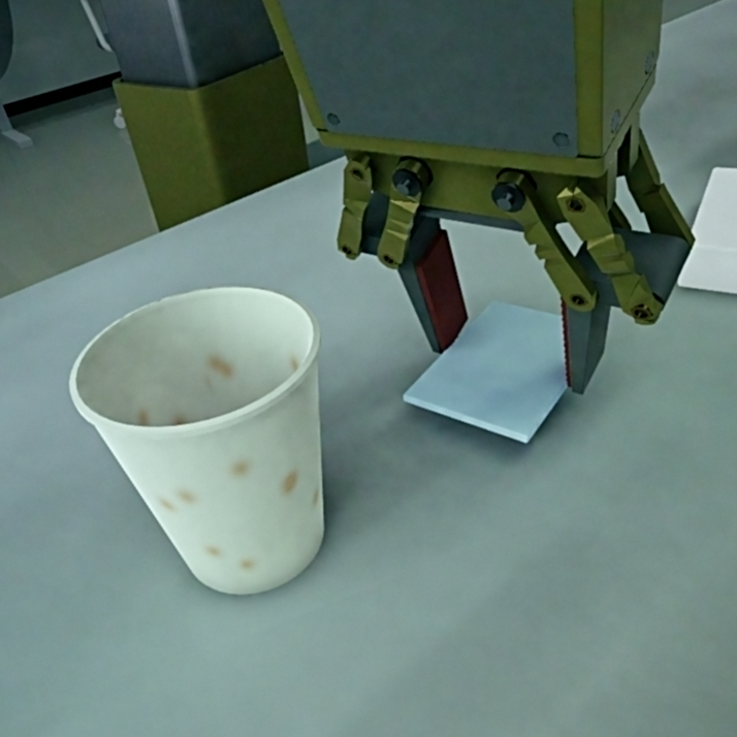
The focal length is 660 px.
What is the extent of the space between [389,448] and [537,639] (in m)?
0.103

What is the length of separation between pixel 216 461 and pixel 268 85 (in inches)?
23.33

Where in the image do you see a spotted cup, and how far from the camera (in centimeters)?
[223, 485], 18.7 centimeters

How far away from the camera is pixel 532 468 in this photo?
26.6 centimetres

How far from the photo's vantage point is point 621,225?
228 millimetres

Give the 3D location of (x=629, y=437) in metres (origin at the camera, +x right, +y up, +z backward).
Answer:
(0.107, -0.029, -0.275)

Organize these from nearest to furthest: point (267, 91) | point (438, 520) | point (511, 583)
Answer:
point (511, 583)
point (438, 520)
point (267, 91)

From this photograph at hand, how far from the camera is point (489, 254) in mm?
414

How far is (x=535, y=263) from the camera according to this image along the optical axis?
39.9 cm

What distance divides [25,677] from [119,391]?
0.101m

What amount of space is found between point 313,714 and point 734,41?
0.792 metres

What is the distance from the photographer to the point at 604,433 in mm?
279

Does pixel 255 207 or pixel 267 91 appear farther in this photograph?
pixel 267 91

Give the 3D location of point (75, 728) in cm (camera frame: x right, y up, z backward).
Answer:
(-9.1, -11.2, -19.4)

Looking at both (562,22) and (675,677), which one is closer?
(562,22)

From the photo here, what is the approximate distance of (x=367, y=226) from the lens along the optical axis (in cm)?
26.5

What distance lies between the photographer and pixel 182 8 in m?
0.595

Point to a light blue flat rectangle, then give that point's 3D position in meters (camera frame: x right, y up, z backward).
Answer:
(482, 375), at (0.048, -0.003, -0.286)

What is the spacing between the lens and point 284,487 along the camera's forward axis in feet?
0.661
